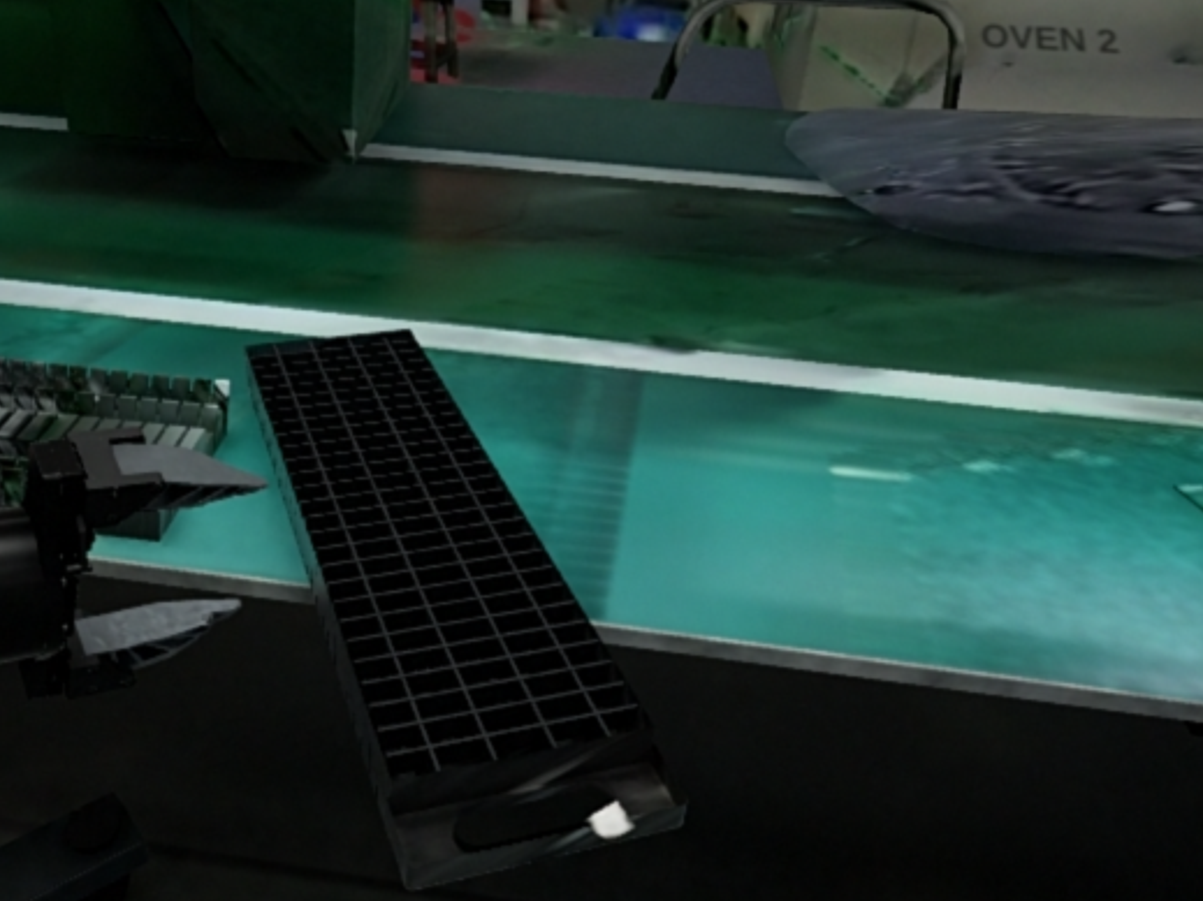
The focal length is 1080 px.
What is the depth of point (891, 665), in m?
0.582
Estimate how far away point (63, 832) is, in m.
1.175
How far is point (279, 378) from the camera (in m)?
0.748
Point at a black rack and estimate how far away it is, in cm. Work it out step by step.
Location: (453, 577)
Opposite edges: (324, 629), (551, 558)
Apparent size = √((551 - 324)² + (629 - 558)²) = 238 px
Physical size ≈ 13.2 cm
Distance from the camera = focal length · physical size / apparent size = 1080 · 13.2 / 238 = 59.9 cm
